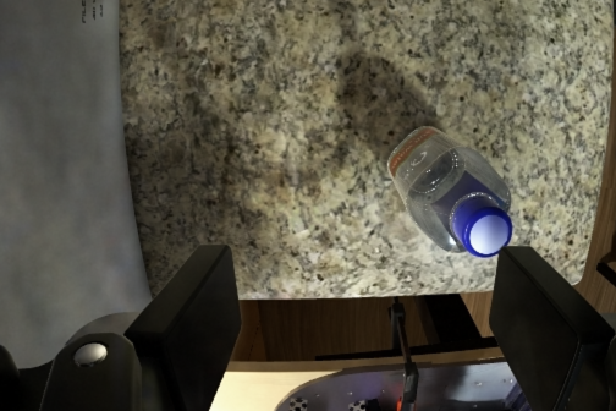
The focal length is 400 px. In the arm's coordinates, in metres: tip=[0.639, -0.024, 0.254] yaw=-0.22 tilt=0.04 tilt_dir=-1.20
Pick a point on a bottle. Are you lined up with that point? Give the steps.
Bottle: pixel (428, 180)
Going straight down, the gripper lands at: (347, 127)
Gap right in the image ≈ 0.048 m
Gap up in the image ≈ -0.016 m
Image right, in the arm's axes = (cos(yaw), sin(yaw)) = (cos(-0.22), sin(-0.22)) = (0.976, -0.218)
Image up, in the arm's axes = (-sin(yaw), cos(yaw)) = (0.218, 0.976)
Move = gap right · image right + gap up · image up = 0.048 · (0.976, -0.218) + (-0.016) · (0.218, 0.976) = (0.043, -0.026) m
New position = tip + move = (0.639, -0.024) + (0.043, -0.026) = (0.682, -0.050) m
Length of the move = √(0.043² + (-0.026)²) = 0.050 m
Lined up (within 0.02 m)? 0.050 ≥ 0.02, so no
